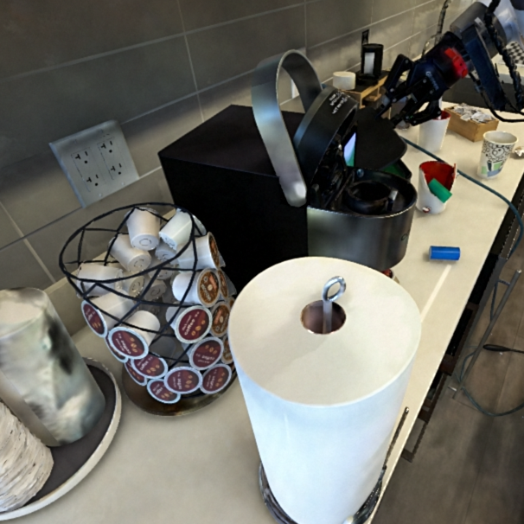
the paper towel roll vs the coffee pod @ column 201, row 288 nearer camera - The paper towel roll
length of the patterned paper cup @ column 488, row 167 - 13 cm
